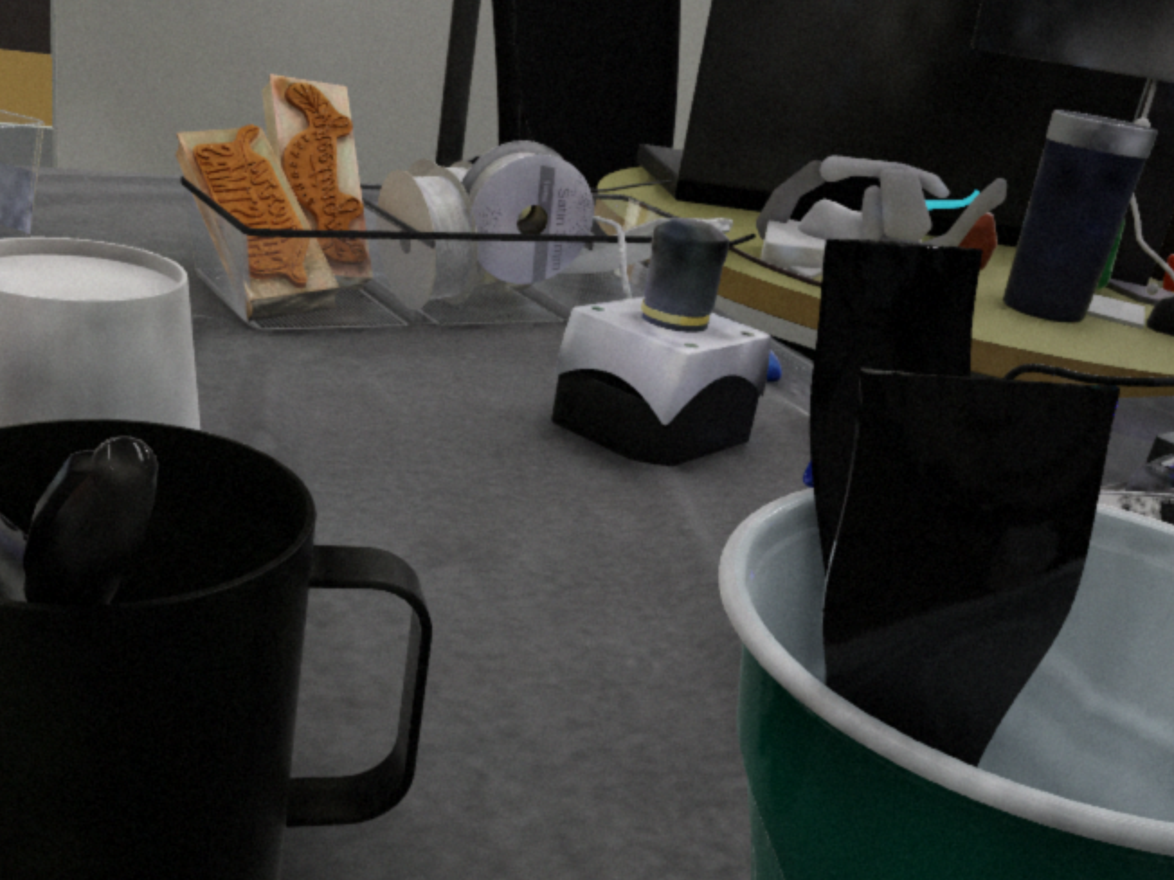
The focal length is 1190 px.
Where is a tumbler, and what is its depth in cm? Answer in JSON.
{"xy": [1066, 260], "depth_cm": 108.2}
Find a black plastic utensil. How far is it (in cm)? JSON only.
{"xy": [1005, 519], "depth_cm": 12.1}
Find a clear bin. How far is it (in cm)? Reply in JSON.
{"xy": [467, 274], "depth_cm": 70.7}
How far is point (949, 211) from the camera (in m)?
1.426
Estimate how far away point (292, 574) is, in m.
0.226
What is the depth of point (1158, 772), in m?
0.204
